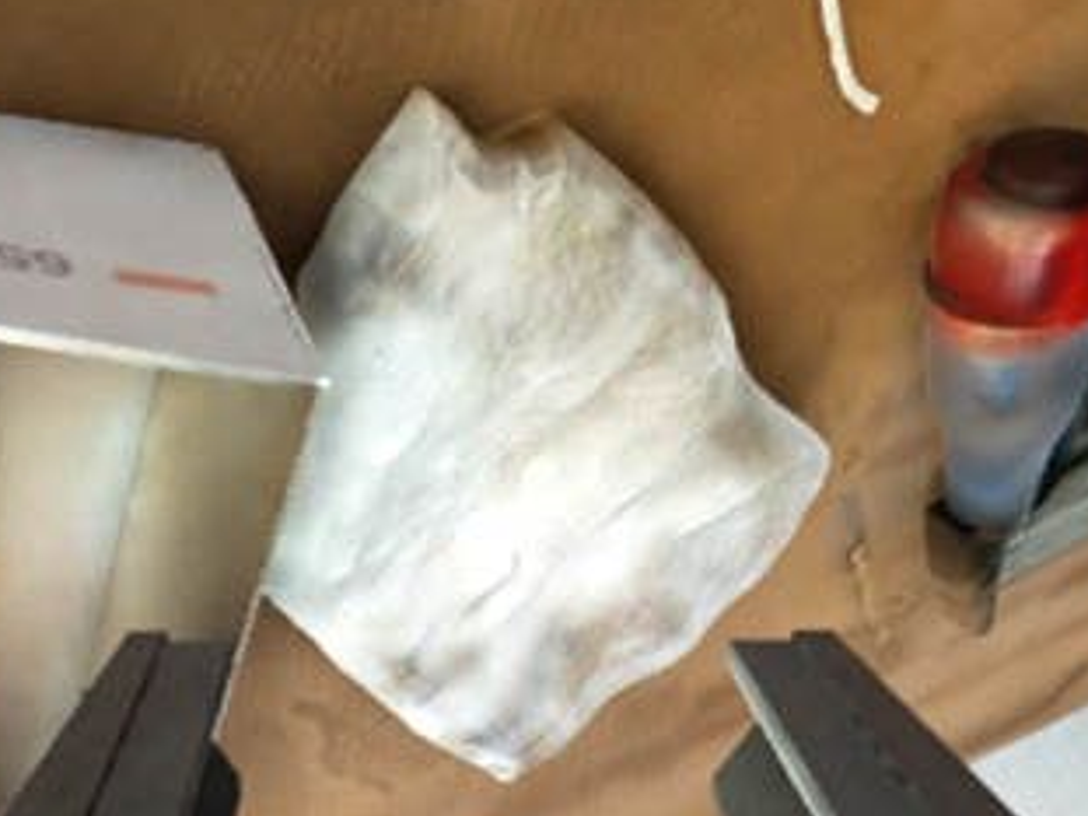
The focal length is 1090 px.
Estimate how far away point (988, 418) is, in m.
0.359
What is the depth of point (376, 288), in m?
0.266
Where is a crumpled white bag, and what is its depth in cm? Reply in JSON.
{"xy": [523, 415], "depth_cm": 30.8}
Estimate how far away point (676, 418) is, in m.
0.314
